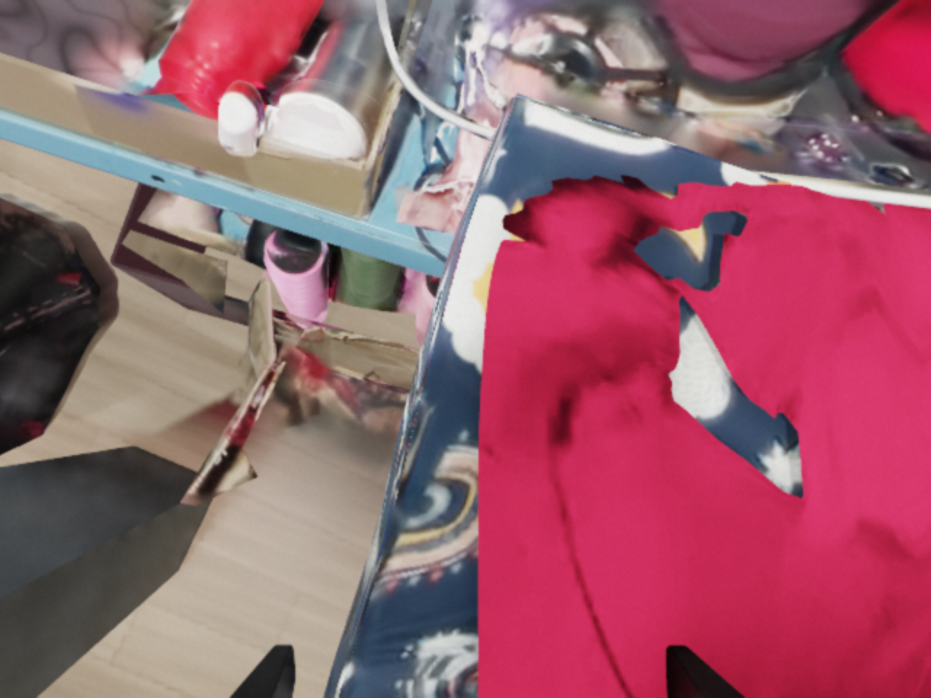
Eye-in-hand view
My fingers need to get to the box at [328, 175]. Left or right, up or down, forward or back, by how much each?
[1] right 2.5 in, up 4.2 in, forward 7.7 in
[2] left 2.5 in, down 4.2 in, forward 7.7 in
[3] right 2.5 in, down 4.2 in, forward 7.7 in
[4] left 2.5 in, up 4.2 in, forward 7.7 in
[4]
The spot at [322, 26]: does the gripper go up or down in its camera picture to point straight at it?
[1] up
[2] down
[1]
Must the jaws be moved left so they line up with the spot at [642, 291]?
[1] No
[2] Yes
[1]
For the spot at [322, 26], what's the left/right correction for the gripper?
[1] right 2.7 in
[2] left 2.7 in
[2]
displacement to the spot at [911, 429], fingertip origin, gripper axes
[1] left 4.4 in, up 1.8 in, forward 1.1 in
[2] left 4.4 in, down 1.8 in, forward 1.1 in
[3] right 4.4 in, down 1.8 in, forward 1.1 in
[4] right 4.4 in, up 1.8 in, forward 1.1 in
[4]
